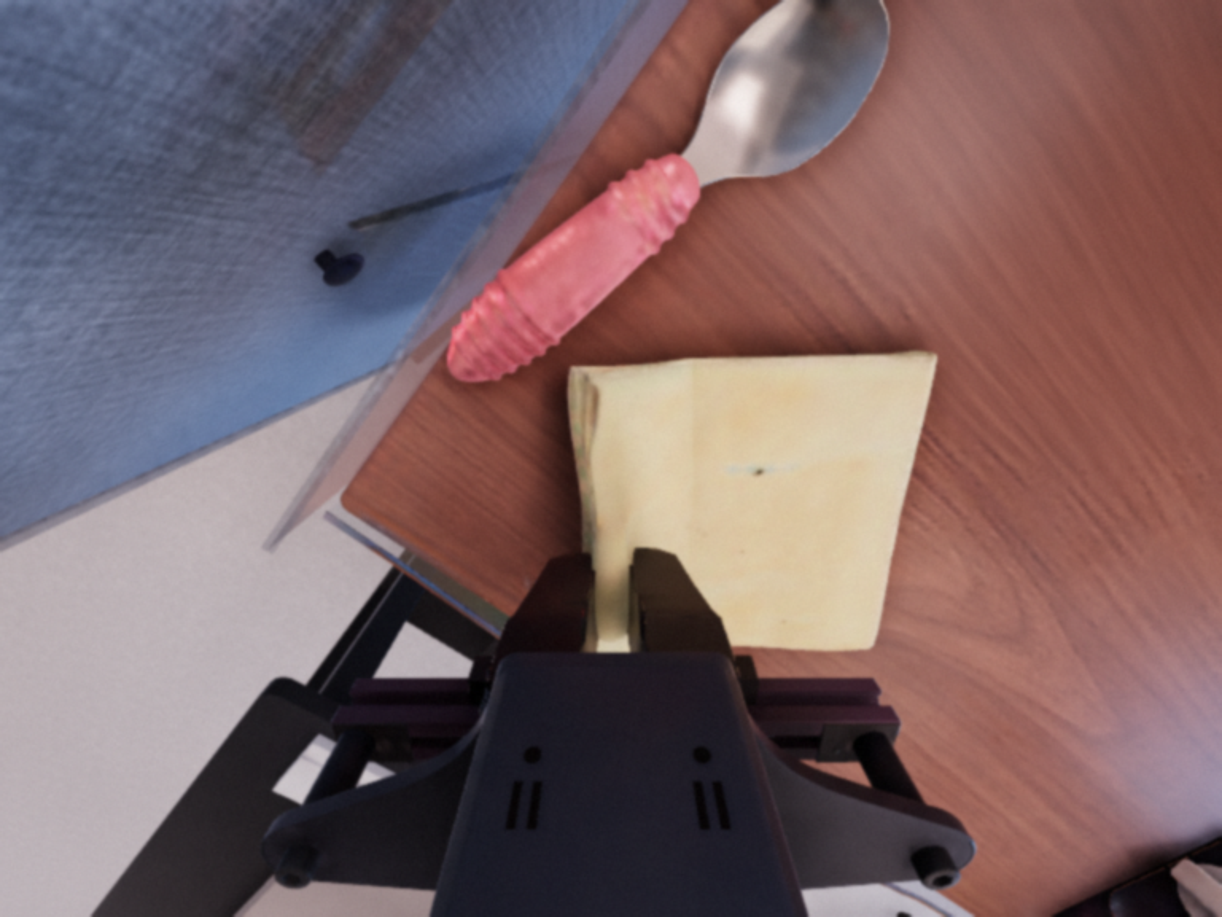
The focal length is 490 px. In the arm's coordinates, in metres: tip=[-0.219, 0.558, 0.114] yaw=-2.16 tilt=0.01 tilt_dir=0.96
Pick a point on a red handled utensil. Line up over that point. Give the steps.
Red handled utensil: pixel (772, 124)
Spot straight below the gripper: (612, 515)
Error right in the image ≈ 0.040 m
Error up in the image ≈ 0.112 m
Image right, in the arm's axes = (cos(yaw), sin(yaw)) = (cos(-2.16), sin(-2.16)) = (-0.556, -0.831)
Image up, in the arm's axes = (-sin(yaw), cos(yaw)) = (0.831, -0.556)
Move = error right × image right + error up × image up = 0.040 × (-0.556, -0.831) + 0.112 × (0.831, -0.556) = (0.071, -0.096) m
Target = tip + move = (-0.219, 0.558) + (0.071, -0.096) = (-0.148, 0.462) m
Length of the move = √(0.071² + (-0.096)²) = 0.119 m
Lined up to begin with (within 0.02 m)? 0.119 ≥ 0.02, so no
